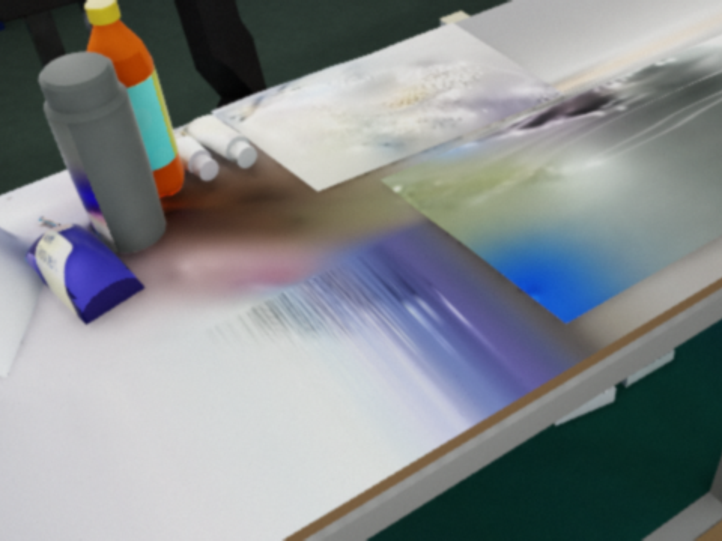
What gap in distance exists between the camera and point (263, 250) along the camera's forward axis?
0.933 meters

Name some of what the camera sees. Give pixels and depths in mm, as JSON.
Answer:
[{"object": "blue package", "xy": [62, 251], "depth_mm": 887}, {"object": "flat whitish rectangle", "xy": [327, 110], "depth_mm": 1070}, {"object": "flat glossy rectangle", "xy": [594, 157], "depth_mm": 947}, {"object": "grey flask", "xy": [112, 149], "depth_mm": 856}, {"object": "white tube", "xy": [236, 154], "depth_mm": 1026}]

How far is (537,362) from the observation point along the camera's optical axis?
2.581 feet

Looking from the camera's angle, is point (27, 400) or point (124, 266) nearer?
point (27, 400)

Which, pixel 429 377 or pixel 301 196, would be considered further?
pixel 301 196

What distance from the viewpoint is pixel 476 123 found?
105.9 centimetres

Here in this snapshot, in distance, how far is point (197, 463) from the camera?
2.438 feet

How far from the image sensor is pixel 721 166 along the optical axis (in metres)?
0.921

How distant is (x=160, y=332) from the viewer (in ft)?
2.817

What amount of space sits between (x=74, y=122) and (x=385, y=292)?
33.3 cm

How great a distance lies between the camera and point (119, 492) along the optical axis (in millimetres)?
730

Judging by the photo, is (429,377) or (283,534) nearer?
(283,534)

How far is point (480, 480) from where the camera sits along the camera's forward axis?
1.258 m

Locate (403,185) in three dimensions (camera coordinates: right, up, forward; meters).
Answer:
(0.048, 0.096, 0.986)

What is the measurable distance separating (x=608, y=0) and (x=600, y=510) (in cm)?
73.3

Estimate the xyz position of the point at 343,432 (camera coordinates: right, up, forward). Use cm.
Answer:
(-1.5, -13.8, 75.2)

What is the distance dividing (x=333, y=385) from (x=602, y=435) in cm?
64.9

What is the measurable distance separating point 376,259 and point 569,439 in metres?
0.552
